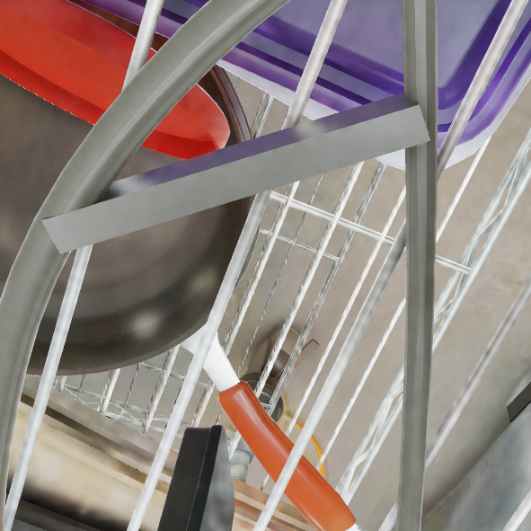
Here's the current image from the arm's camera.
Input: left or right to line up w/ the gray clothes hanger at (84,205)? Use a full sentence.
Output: Aligning the TCP with the gray clothes hanger requires a shift to the left.
